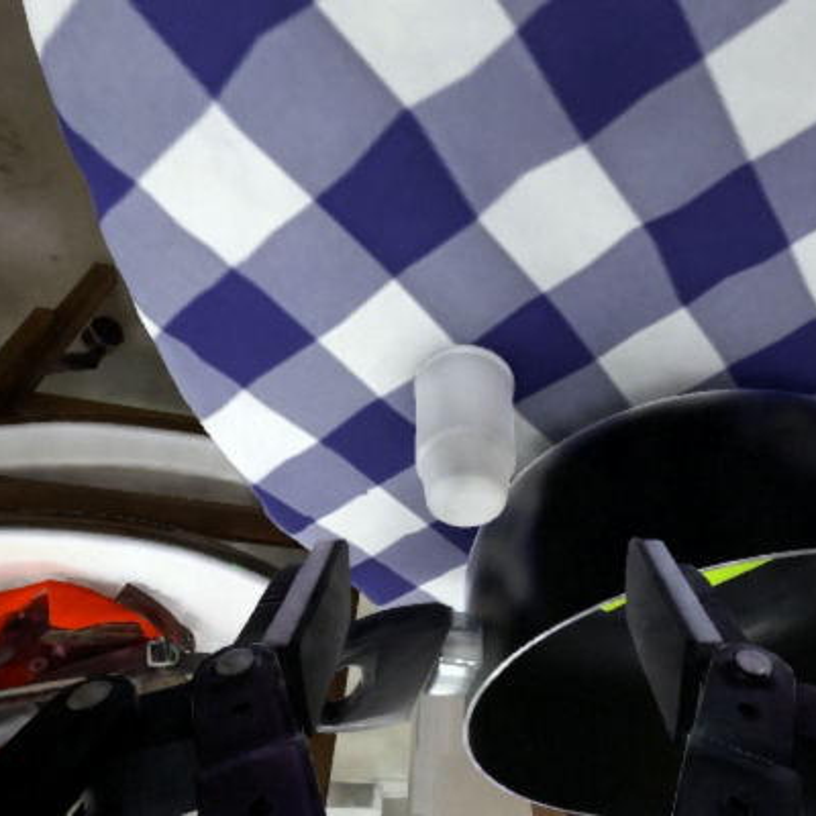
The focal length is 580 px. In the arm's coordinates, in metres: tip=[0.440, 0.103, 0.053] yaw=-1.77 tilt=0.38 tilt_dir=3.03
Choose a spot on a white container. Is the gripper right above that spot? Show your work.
White container: pixel (474, 462)
Going straight down, the gripper lands at: (473, 306)
Gap right in the picture: about -0.002 m
Gap up in the picture: about -0.026 m
Picture right, in the arm's axes = (cos(yaw), sin(yaw)) = (cos(-1.77), sin(-1.77)) = (-0.198, -0.980)
Picture up, in the arm's axes = (-sin(yaw), cos(yaw)) = (0.980, -0.198)
Move = gap right * picture right + gap up * picture up = -0.002 * (-0.198, -0.980) + (-0.026) * (0.980, -0.198) = (-0.025, 0.007) m
Goal = tip + move = (0.440, 0.103) + (-0.025, 0.007) = (0.415, 0.110) m
Length of the move = sqrt((-0.025)^2 + 0.007^2) = 0.026 m
Lined up (within 0.02 m)? 0.026 >= 0.02, so no
